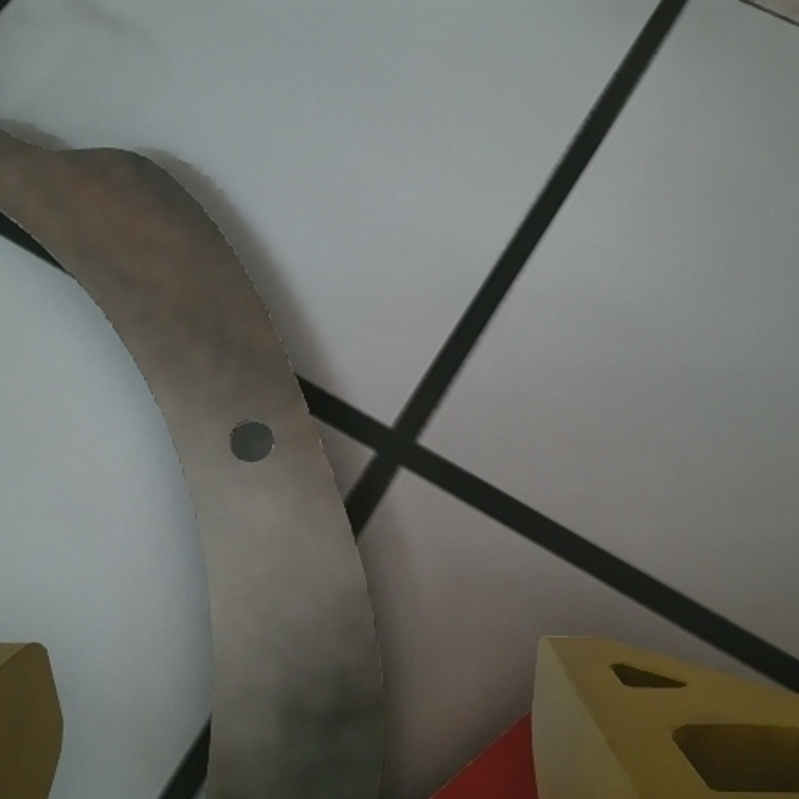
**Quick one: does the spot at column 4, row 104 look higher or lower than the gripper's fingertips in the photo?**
higher

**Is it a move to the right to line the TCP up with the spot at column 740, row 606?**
yes

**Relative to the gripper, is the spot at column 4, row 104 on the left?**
yes

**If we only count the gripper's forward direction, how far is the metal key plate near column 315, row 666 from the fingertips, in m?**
~0.018 m

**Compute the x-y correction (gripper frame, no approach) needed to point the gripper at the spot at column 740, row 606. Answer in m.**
right: 0.056 m and down: 0.012 m

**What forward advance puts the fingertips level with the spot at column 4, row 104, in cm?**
~8.5 cm

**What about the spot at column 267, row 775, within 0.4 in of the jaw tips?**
no

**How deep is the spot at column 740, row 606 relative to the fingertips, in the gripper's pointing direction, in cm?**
~2.7 cm

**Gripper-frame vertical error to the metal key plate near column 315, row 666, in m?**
down: 0.014 m

